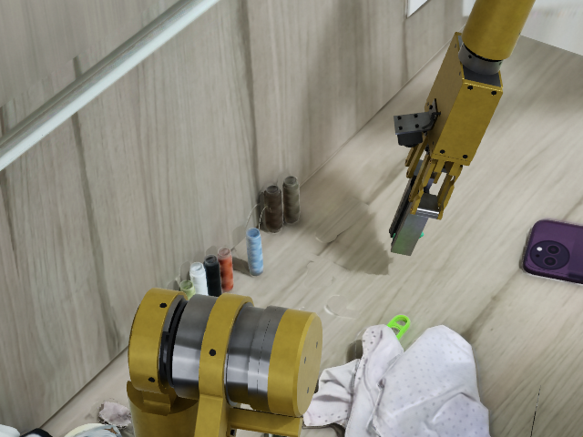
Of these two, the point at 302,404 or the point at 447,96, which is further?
the point at 447,96

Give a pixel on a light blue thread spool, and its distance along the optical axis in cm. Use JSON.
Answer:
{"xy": [253, 251], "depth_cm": 173.9}

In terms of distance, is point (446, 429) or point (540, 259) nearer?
point (446, 429)

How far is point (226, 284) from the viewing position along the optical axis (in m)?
1.735

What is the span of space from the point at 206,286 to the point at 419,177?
0.246 meters

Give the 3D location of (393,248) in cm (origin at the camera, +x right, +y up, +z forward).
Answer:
(10.3, -3.0, 171.4)

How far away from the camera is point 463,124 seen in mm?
1579

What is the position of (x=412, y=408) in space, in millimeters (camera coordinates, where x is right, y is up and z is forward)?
(113, -177, 1570)

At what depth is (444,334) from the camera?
1667mm

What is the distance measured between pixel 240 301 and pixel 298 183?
0.811 meters

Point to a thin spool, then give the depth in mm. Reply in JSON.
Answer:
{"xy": [294, 202], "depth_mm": 1801}

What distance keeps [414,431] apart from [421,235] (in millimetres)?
239

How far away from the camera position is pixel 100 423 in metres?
1.609

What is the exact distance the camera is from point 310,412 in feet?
5.302

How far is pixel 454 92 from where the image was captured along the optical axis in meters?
1.570

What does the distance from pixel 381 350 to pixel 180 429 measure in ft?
1.997

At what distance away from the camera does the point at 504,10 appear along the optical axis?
1515 millimetres

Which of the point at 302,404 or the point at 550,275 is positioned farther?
the point at 550,275

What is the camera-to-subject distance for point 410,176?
1691mm
